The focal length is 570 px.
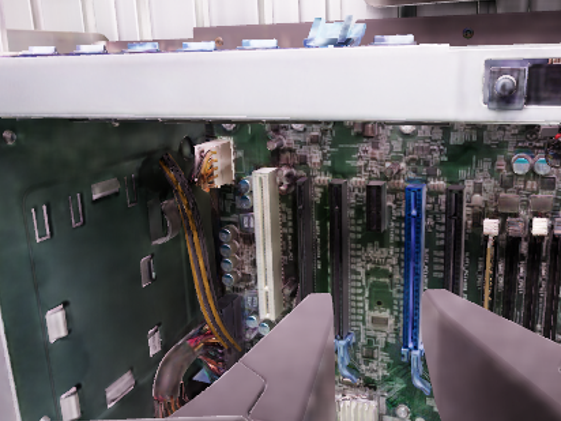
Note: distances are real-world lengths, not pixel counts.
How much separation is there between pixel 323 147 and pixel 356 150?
0.018 meters

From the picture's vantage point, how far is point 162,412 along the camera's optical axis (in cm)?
28.4

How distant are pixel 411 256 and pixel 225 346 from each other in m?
0.121

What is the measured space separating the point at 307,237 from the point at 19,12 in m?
0.244

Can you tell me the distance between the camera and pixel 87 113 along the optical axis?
16.9 centimetres

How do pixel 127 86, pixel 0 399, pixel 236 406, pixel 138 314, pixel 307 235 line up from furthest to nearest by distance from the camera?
1. pixel 307 235
2. pixel 138 314
3. pixel 0 399
4. pixel 127 86
5. pixel 236 406

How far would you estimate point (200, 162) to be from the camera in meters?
0.299

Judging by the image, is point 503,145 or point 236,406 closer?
point 236,406

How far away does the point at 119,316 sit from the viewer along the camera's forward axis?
0.274 meters

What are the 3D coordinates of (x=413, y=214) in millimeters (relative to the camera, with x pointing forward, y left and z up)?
(282, -67, -2)

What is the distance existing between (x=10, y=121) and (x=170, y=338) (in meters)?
0.151

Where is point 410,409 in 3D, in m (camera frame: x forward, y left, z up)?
(0.322, -0.075, -0.114)

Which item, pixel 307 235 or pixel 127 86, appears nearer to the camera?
pixel 127 86

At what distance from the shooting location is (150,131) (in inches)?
11.20

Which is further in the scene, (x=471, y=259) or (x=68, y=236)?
(x=471, y=259)

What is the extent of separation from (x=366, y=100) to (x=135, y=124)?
0.537 ft

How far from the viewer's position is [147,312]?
0.295 metres

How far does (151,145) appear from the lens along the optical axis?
0.286 metres

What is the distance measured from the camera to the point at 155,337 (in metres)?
0.301

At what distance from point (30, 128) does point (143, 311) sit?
4.41 inches

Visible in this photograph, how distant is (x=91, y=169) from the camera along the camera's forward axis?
0.249m

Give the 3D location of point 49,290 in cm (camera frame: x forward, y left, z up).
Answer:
(23.3, 9.1, -3.2)

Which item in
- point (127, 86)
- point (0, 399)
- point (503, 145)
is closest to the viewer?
point (127, 86)
